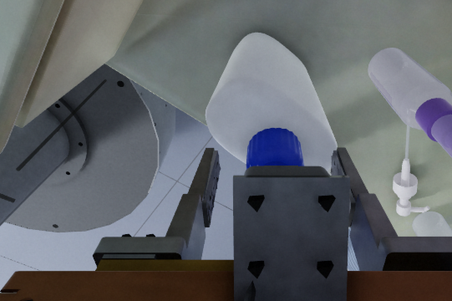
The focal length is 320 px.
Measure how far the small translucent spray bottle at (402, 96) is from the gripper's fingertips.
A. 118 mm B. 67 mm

A.

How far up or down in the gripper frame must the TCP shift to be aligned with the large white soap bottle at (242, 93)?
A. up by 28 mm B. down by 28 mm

A.

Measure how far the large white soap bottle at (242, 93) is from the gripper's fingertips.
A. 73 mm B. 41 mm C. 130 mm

B.

